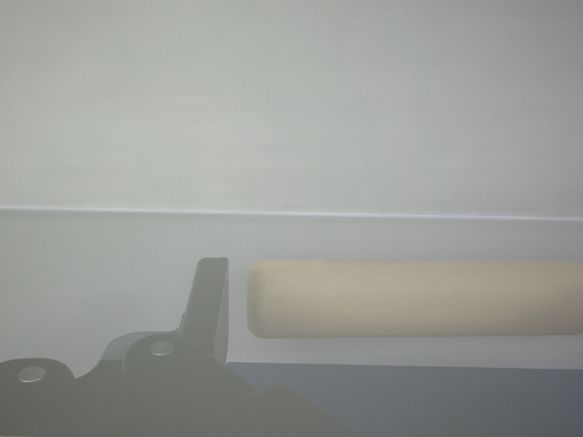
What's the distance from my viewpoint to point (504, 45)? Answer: About 6.3 inches.
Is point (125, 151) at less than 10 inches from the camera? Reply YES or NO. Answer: YES.
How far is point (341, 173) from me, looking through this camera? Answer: About 6.7 inches.
